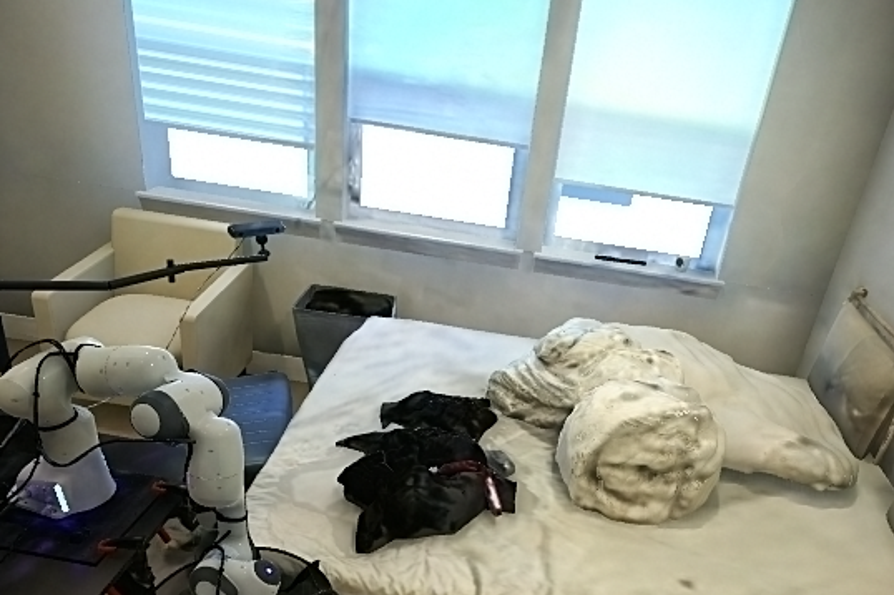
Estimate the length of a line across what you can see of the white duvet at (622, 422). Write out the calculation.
Real size ~ 127.4 cm
Edge pixels: (492, 406), (850, 451)
Apparent size = sqrt((850 - 492)**2 + (451 - 406)**2) = 361 px
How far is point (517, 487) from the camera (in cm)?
213.5
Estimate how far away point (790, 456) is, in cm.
225.9
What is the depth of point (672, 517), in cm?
210.9
